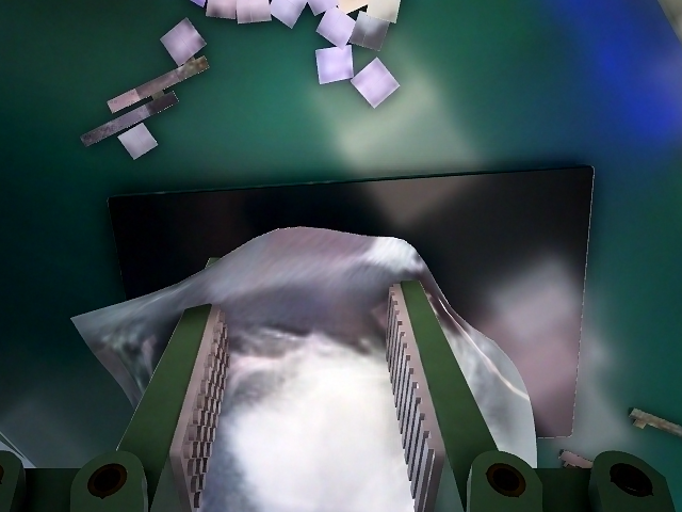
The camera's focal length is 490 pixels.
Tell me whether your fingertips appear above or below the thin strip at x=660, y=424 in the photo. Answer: above
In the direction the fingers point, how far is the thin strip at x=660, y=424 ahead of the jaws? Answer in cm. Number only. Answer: 2.8
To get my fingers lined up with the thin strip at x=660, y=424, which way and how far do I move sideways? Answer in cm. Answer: right: 15.9
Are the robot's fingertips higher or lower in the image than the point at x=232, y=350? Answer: higher
